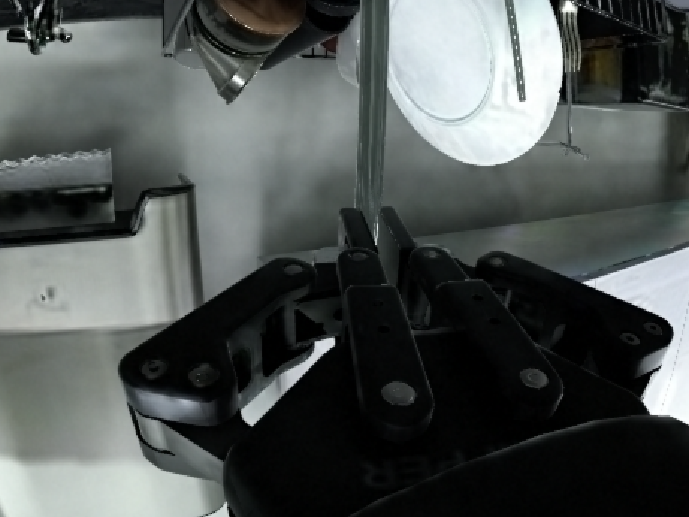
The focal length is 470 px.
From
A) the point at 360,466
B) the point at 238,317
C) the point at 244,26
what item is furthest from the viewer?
the point at 244,26

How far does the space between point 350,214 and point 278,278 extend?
53 mm

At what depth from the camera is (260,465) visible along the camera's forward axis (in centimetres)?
6.7

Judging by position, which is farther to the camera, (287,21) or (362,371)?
(287,21)

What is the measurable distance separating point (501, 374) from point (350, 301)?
0.118 ft

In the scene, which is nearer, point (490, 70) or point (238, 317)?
point (238, 317)

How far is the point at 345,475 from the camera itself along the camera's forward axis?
67mm

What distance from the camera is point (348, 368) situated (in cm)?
9.0

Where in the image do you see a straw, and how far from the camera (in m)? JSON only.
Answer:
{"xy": [368, 150], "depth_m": 0.154}

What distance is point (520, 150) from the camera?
386 millimetres

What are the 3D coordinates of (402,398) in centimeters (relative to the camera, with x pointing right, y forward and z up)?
(1.0, 7.3, -2.3)

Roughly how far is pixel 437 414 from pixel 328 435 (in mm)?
20

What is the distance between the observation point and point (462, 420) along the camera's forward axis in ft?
0.256

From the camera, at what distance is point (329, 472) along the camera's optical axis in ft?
0.220

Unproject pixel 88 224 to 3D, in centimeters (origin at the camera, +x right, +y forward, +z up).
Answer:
(-29.4, 48.3, 3.5)

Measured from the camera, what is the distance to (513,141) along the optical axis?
0.383 metres

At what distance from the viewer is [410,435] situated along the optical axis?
0.237 ft

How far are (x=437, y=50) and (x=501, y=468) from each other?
1.326 feet
